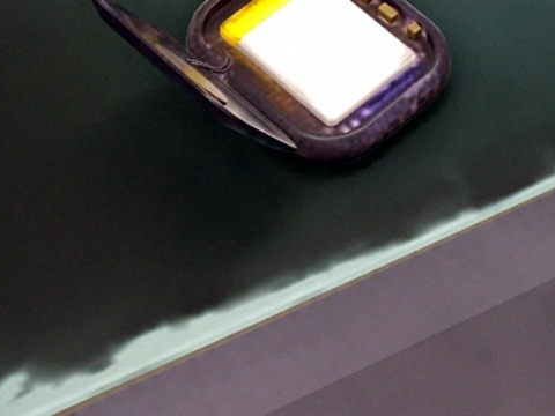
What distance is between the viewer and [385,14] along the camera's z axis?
0.371m

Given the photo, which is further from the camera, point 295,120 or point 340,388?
point 340,388

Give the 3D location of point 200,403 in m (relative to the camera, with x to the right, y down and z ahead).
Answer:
(-0.050, 0.129, 1.176)

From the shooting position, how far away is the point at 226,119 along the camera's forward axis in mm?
319

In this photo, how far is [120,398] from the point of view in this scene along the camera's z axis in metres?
1.179

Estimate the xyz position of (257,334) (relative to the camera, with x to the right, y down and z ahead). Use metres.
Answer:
(-0.014, 0.085, 1.204)

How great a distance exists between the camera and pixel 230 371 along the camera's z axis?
3.901 ft

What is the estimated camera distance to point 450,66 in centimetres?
36.8

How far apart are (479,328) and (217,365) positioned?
0.582 feet

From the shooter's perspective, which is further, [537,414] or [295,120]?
[537,414]

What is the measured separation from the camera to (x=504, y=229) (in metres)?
1.247

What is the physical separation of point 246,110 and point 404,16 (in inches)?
1.74

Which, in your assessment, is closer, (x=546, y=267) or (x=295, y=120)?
(x=295, y=120)

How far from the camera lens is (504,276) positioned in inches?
48.27

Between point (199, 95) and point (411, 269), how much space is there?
919 mm

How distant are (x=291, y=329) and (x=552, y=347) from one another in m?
0.175

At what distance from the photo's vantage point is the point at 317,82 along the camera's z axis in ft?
1.185

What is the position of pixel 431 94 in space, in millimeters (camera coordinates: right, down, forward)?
(31, -23, 363)

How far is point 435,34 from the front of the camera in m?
0.368

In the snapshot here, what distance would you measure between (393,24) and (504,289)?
86.4cm

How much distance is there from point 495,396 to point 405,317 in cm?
8.3
